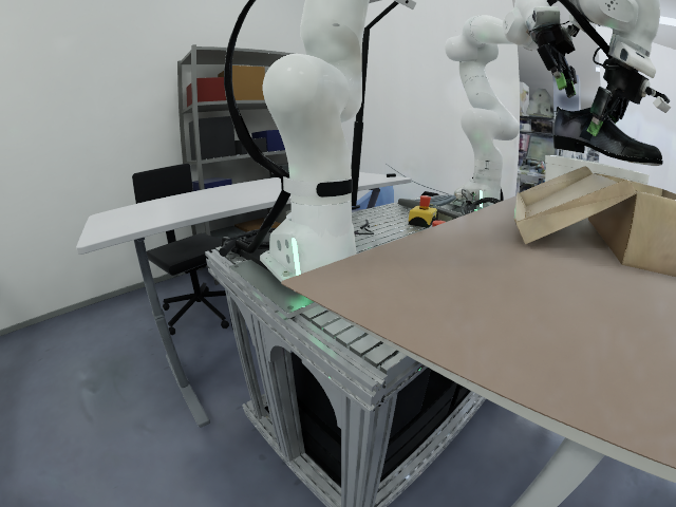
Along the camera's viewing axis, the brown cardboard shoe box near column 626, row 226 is 13 in out.
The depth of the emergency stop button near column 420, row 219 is 37 in.
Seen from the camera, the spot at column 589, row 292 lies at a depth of 11 in.
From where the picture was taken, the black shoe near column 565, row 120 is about 20 in away.
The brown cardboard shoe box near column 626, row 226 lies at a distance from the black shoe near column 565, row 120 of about 12 in.
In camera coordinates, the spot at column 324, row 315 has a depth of 20 in.
